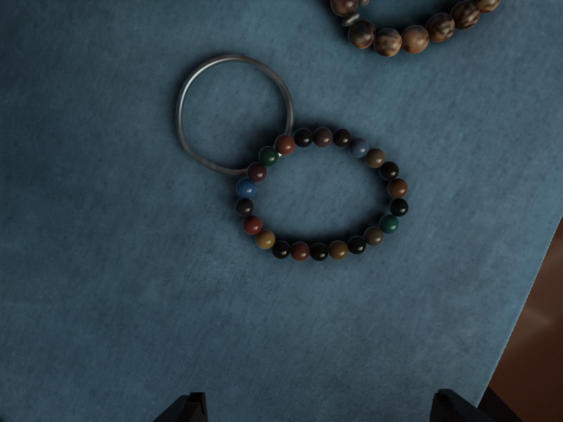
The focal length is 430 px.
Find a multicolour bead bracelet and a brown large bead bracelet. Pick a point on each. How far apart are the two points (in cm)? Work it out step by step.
Multicolour bead bracelet: at (336, 248), depth ≈ 18.1 cm
Brown large bead bracelet: at (445, 29), depth ≈ 17.0 cm
Offset across the image ≈ 9.7 cm
Depth offset = 18.1 - 17.0 = 1.1 cm
Straight-line distance = √(offset across the image² + depth offset²) = √(9.7² + 1.1²) = 9.8 cm
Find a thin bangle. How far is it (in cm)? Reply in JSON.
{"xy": [192, 153], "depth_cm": 18.1}
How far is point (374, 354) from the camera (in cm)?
19.3
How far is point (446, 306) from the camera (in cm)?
19.2
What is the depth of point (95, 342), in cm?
19.2
